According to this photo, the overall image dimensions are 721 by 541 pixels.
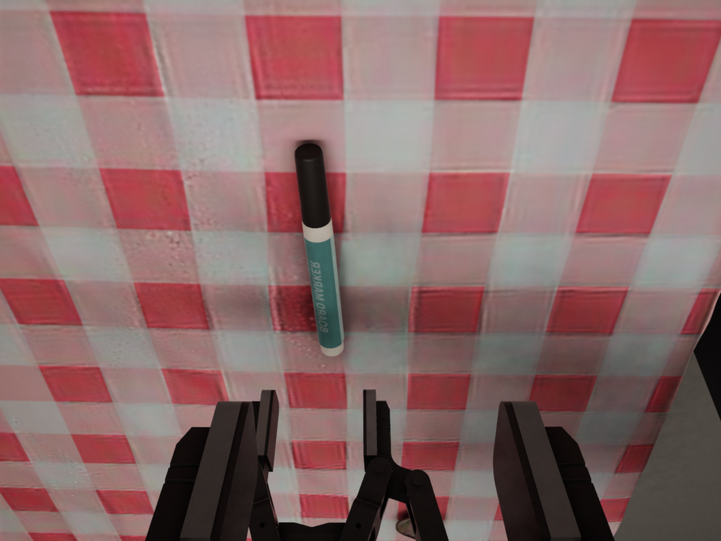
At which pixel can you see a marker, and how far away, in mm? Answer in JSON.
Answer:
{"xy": [323, 248], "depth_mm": 386}

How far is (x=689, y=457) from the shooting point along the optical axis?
180.3 centimetres

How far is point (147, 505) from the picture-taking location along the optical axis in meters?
0.61

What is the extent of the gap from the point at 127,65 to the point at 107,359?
0.22 meters

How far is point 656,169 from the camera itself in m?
0.37

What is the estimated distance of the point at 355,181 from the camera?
0.37 meters

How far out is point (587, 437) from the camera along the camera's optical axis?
1.753 feet

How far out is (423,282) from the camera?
42.4cm

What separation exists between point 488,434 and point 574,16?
0.32 m

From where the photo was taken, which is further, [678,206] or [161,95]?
[678,206]

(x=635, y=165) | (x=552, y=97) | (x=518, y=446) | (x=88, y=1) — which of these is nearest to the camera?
(x=518, y=446)

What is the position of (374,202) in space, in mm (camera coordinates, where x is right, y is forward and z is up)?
(7, 383, 35)

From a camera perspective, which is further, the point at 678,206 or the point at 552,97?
the point at 678,206

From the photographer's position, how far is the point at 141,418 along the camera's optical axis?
52.5cm

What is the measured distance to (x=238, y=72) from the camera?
0.33 m

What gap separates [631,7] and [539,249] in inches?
5.45

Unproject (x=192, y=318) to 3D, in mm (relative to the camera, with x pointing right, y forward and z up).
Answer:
(-101, 448, -29)

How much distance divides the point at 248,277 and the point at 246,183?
0.224 ft

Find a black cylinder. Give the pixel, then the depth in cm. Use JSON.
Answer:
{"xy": [310, 154], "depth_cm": 34.9}
